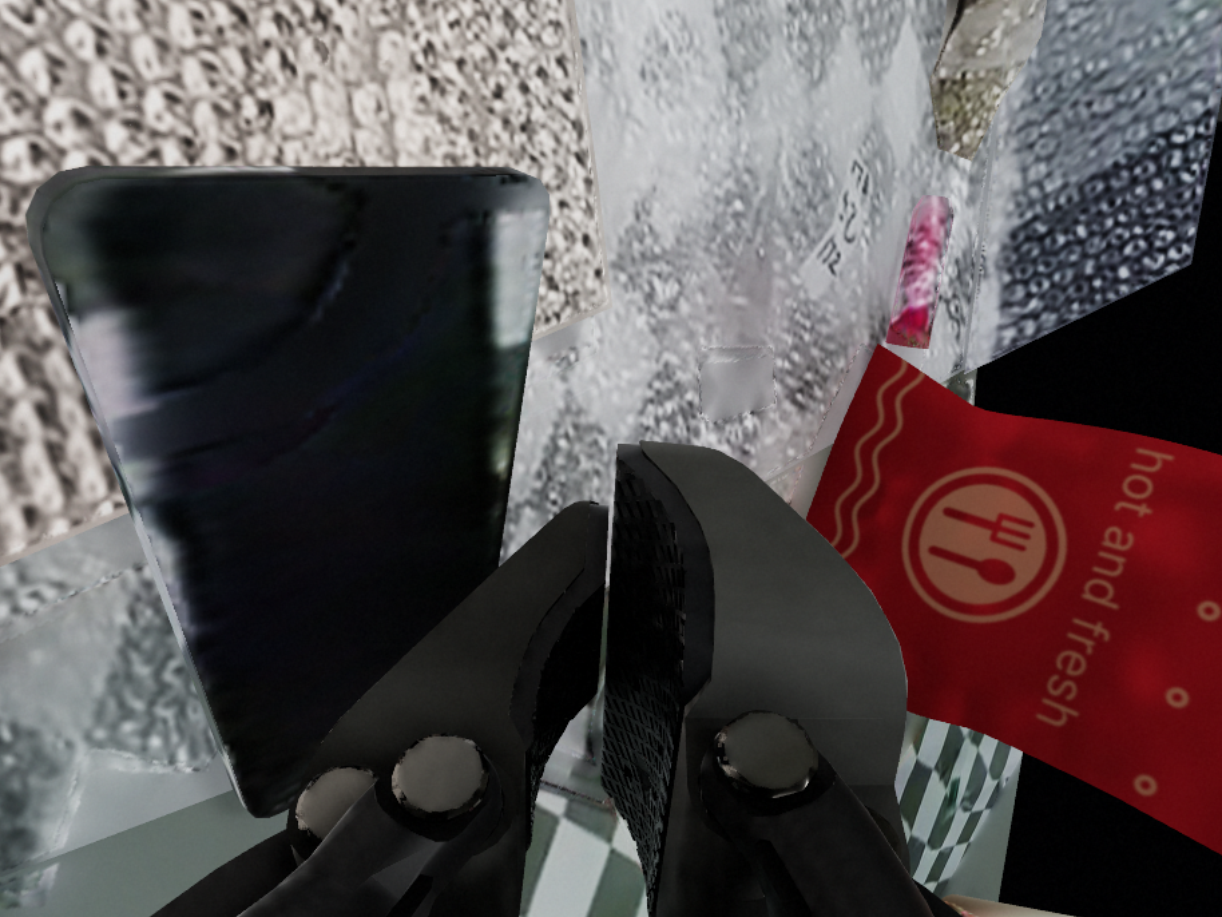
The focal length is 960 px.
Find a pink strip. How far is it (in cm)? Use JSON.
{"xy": [923, 305], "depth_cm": 35.0}
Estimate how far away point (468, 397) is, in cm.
19.3
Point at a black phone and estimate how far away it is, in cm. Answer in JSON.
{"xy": [297, 340], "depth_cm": 15.7}
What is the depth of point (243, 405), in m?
0.155
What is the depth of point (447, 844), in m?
0.075
